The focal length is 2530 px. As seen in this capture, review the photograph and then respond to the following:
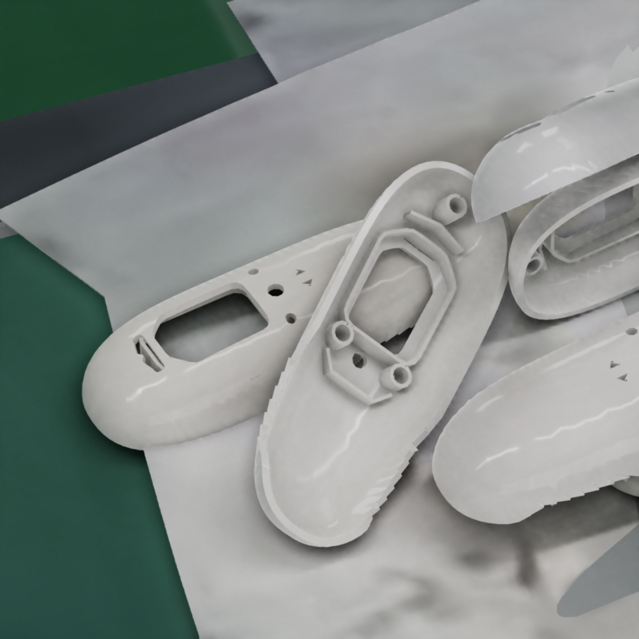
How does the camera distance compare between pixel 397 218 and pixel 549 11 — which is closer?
pixel 397 218

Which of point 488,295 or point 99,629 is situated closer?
point 99,629

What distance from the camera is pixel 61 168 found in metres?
0.637

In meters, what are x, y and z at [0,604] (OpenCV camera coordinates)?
(-0.069, 0.062, 0.551)

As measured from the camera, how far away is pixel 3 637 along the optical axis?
0.546 meters

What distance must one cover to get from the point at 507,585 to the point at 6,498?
11.5cm

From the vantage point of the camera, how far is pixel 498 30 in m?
0.663

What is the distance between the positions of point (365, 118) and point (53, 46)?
10.2cm

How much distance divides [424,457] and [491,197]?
2.42 inches

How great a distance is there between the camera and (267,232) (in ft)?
2.018

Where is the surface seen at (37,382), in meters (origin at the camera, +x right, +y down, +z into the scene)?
(-0.066, 0.015, 0.594)

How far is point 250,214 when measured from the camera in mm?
619

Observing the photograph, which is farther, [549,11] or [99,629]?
[549,11]

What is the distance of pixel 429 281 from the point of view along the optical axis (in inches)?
23.30

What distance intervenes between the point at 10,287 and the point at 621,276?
0.484 ft

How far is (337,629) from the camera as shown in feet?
1.770

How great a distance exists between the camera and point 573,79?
0.652 meters
